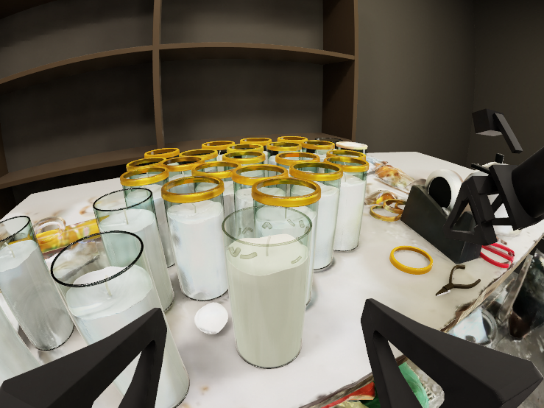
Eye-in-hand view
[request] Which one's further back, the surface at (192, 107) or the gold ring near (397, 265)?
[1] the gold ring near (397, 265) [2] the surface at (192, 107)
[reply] [2]
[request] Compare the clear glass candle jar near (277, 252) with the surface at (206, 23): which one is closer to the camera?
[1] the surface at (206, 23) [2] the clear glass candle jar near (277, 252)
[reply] [2]
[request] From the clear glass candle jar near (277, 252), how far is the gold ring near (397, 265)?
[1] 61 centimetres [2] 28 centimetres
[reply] [2]
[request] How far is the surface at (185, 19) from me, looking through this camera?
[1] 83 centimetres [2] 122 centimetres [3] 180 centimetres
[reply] [2]
